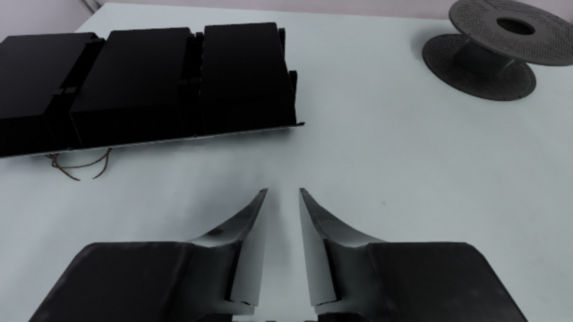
How far laterally do the gripper fingers have to travel to be aligned with the dark grey spool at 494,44? 31.2 cm right.
What forward distance along the tool axis separates the fingertips from the spot at 25,192? Approximately 3.4 cm.
How far apart are the jaw tips and the spot at 412,83? Approximately 32.9 cm.
How far does the hand have to reach forward to get level with the dark grey spool? Approximately 22.0 cm.
Horizontal alignment with the spot at 158,148 requires moving which way, left or right? Left.
The spot at 25,192 sideways from the fingers: how far? 31.7 cm left.
